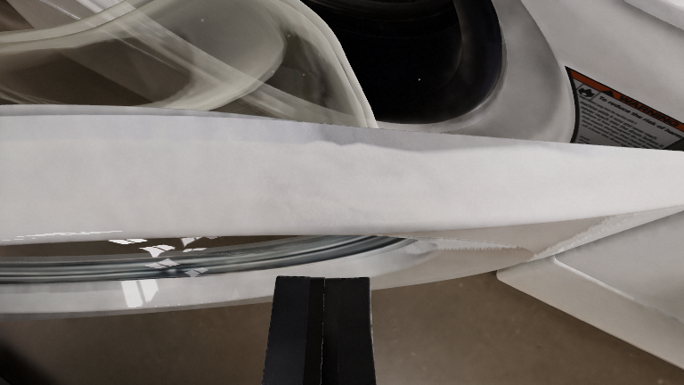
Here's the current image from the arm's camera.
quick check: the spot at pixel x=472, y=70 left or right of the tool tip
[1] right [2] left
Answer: [1]
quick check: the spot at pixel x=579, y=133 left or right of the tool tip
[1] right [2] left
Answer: [1]
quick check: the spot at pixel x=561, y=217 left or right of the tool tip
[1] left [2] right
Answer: [2]
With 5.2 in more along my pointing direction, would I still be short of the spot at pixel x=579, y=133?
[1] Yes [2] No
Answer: [1]
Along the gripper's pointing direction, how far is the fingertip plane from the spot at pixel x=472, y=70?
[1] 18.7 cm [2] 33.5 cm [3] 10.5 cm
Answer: [2]
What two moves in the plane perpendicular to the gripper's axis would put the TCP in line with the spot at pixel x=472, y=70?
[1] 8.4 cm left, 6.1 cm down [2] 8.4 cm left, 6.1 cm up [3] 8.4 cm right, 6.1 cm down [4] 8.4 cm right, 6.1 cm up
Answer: [3]
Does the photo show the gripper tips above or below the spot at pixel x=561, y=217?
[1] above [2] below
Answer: [2]
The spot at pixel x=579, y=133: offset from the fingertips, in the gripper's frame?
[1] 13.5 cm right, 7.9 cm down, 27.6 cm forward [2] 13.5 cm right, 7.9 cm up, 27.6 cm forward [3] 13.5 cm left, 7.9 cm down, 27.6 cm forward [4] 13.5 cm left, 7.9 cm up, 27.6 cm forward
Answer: [1]
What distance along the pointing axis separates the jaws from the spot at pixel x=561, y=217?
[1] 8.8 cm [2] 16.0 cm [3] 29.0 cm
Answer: [2]
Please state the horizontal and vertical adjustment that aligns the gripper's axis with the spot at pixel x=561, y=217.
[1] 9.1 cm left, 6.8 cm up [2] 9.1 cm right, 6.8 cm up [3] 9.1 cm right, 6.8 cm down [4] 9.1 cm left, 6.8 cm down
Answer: [3]
